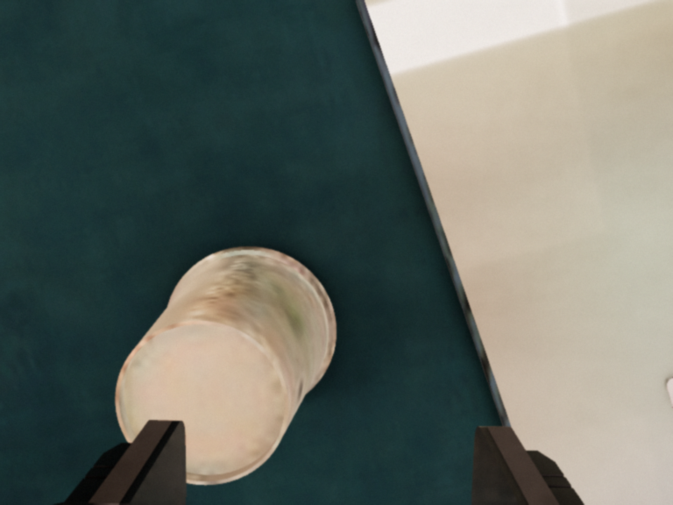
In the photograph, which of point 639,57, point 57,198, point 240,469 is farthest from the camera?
point 57,198

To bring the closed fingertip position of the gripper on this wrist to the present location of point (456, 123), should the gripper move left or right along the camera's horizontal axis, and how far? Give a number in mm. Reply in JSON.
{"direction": "right", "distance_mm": 50}

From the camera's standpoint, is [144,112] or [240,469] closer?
[240,469]

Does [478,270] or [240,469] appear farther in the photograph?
[478,270]

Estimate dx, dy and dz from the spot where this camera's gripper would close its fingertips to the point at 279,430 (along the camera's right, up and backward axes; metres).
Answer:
(-0.016, -0.010, -0.070)

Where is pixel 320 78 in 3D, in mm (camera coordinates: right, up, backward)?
(-7, 70, -276)

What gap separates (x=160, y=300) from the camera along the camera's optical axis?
0.965 feet

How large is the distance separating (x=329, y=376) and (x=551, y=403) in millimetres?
96

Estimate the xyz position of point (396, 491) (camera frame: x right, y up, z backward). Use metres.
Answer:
(0.027, -0.107, -0.308)

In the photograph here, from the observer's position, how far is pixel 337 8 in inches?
10.68

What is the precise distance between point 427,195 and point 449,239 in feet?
0.068

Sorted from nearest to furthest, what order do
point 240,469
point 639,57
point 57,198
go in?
point 240,469 < point 639,57 < point 57,198

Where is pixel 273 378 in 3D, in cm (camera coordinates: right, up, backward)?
(-1.9, -3.9, -21.3)

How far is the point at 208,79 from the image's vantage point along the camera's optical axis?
277 mm

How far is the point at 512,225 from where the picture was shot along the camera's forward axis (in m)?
0.280

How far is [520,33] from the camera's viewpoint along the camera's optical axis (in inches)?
10.48

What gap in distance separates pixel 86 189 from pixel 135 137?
3.1 cm

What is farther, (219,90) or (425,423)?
(425,423)

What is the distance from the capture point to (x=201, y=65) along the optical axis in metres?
0.276

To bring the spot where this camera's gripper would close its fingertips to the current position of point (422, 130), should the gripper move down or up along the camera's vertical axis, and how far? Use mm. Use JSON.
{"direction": "up", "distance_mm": 95}

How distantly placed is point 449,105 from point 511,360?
0.109 meters

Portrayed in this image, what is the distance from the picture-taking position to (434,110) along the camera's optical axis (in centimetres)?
27.2

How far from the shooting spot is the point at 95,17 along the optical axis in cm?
27.4

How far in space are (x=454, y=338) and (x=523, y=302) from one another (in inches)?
1.30

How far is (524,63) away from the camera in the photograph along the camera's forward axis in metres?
0.268

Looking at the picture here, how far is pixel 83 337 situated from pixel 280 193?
4.22 inches

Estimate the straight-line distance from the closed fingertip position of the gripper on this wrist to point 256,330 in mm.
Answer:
74
